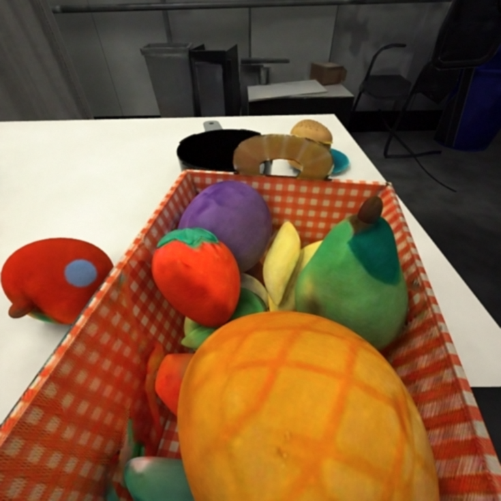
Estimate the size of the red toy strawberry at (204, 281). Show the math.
Real size ≈ 6.1 cm
Edge pixels: (161, 238), (234, 310)
Apparent size = √((234 − 161)² + (310 − 238)²) = 103 px
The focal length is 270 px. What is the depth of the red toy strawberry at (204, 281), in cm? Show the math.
Distance = focal length × real size ÷ apparent size = 270 × 6.1 ÷ 103 = 16.0 cm
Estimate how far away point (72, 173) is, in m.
0.45
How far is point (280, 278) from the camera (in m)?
0.19
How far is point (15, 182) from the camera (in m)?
0.43
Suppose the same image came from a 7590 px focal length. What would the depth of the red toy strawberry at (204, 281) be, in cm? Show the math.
Distance = focal length × real size ÷ apparent size = 7590 × 6.1 ÷ 103 = 449.5 cm
